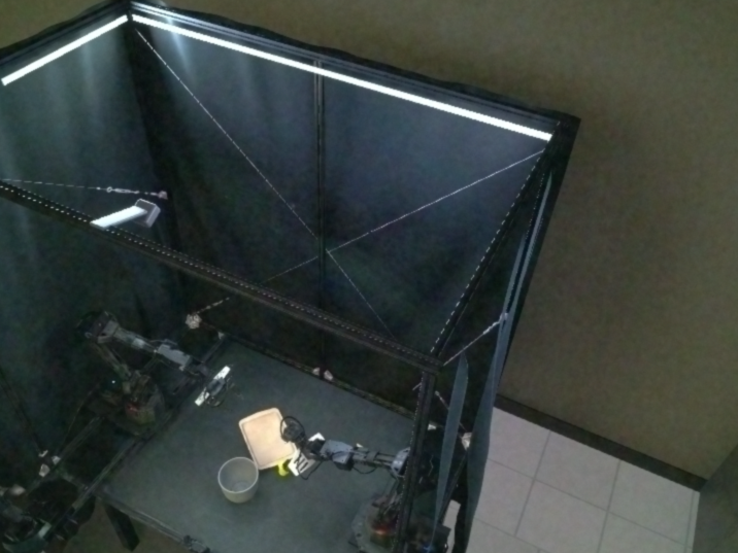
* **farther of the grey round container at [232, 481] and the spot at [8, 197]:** grey round container at [232, 481]
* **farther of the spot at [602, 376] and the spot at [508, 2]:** spot at [602, 376]
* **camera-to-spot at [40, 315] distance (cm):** 205
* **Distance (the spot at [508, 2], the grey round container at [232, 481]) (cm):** 178
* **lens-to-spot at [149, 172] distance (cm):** 214
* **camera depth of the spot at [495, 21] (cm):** 213
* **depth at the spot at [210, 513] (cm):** 208
